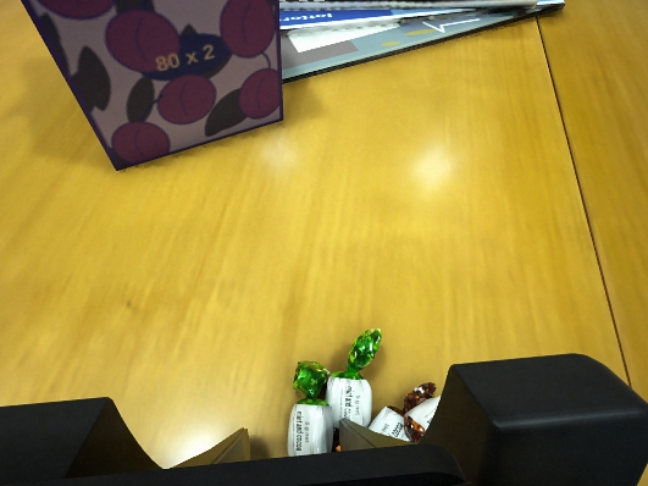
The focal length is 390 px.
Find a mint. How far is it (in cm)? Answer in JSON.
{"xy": [319, 436], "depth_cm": 14.4}
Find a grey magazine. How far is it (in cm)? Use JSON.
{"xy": [294, 50], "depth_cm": 30.2}
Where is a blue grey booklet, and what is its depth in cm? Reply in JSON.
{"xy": [313, 20], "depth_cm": 31.4}
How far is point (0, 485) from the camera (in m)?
0.038
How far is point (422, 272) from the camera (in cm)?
20.0
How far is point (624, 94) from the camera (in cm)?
28.0
